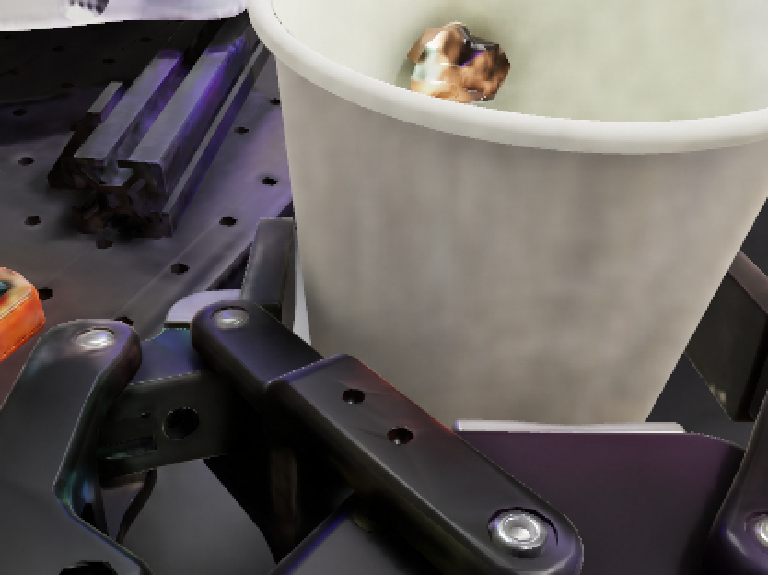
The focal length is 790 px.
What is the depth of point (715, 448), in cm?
9.7
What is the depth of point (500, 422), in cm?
10.1
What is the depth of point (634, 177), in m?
0.092
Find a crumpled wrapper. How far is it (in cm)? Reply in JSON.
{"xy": [435, 58], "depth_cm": 14.8}
